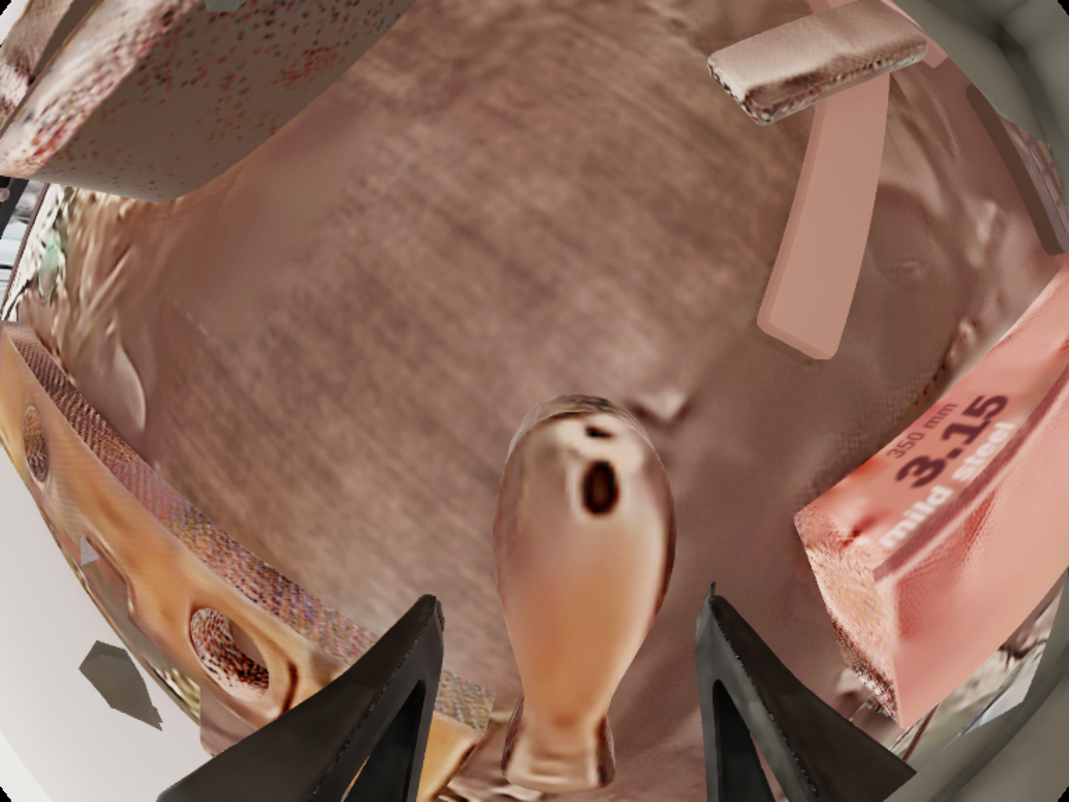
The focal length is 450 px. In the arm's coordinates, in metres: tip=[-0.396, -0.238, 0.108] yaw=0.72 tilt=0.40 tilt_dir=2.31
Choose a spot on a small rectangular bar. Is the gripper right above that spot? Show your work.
Small rectangular bar: pixel (813, 70)
Going straight down, the gripper lands at: (572, 590)
Gap right in the picture ~ 0.063 m
Gap up in the picture ~ 0.138 m
Picture right, in the arm's axes = (cos(yaw), sin(yaw)) = (cos(0.72), sin(0.72)) = (0.752, 0.659)
Picture up, in the arm's axes = (-sin(yaw), cos(yaw)) = (-0.659, 0.752)
Move = gap right * picture right + gap up * picture up = 0.063 * (0.752, 0.659) + 0.138 * (-0.659, 0.752) = (-0.044, 0.145) m
Goal = tip + move = (-0.396, -0.238) + (-0.044, 0.145) = (-0.440, -0.093) m
Distance to move = sqrt((-0.044)**2 + 0.145**2) = 0.152 m
Lined up (within 0.02 m)? 0.152 >= 0.02, so no
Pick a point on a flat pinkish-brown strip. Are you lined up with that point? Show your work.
Flat pinkish-brown strip: pixel (838, 148)
Going straight down, the gripper lands at: (572, 590)
Gap right in the picture ~ 0.069 m
Gap up in the picture ~ 0.119 m
Picture right, in the arm's axes = (cos(yaw), sin(yaw)) = (cos(0.72), sin(0.72)) = (0.752, 0.659)
Picture up, in the arm's axes = (-sin(yaw), cos(yaw)) = (-0.659, 0.752)
Move = gap right * picture right + gap up * picture up = 0.069 * (0.752, 0.659) + 0.119 * (-0.659, 0.752) = (-0.027, 0.135) m
Goal = tip + move = (-0.396, -0.238) + (-0.027, 0.135) = (-0.423, -0.103) m
Distance to move = sqrt((-0.027)**2 + 0.135**2) = 0.138 m
Lined up (within 0.02 m)? 0.138 >= 0.02, so no
